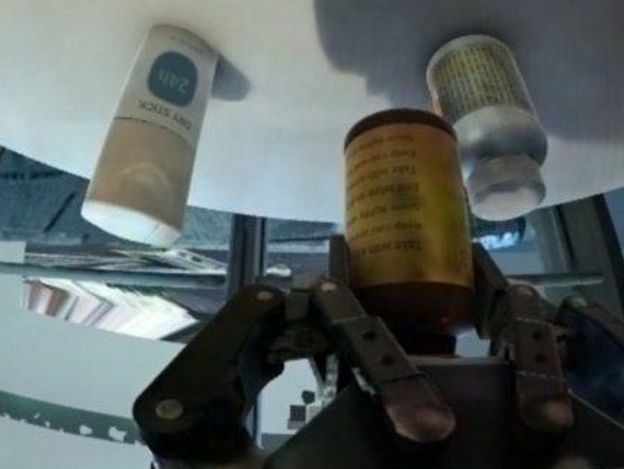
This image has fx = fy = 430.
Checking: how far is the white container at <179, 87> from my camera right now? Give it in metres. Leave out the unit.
0.197

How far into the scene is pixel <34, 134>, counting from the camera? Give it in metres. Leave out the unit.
0.291

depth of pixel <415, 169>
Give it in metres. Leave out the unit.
0.147

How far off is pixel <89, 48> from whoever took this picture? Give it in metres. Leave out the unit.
0.221

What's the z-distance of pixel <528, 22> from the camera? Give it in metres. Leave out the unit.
0.202

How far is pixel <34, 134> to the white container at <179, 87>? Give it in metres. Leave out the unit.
0.184

